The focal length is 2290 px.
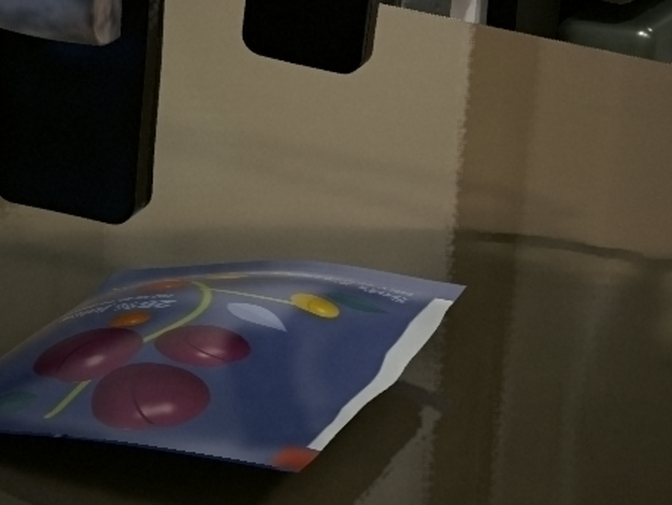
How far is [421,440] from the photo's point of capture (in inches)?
14.48

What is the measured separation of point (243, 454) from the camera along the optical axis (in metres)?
0.338

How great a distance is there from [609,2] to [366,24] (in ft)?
4.296

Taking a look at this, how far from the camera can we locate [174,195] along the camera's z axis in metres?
0.463

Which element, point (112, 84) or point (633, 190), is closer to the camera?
point (112, 84)

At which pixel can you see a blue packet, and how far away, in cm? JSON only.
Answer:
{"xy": [155, 376], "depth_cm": 35.6}

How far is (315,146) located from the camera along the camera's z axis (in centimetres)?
49.7

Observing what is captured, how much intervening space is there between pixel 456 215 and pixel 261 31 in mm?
82

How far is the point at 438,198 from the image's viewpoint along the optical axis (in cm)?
47.3

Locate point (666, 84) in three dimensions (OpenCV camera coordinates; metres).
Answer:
(0.081, -0.041, 0.559)

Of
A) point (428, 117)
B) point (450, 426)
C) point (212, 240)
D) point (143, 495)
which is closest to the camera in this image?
point (143, 495)

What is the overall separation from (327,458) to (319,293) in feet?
0.120

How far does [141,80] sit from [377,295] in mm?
98

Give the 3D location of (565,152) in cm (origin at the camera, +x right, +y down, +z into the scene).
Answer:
(5.1, -2.2, 50.6)

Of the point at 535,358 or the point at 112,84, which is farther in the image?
the point at 535,358

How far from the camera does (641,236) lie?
1.513 ft

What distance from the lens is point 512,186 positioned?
19.02 inches

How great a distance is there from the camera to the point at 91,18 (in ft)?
0.961
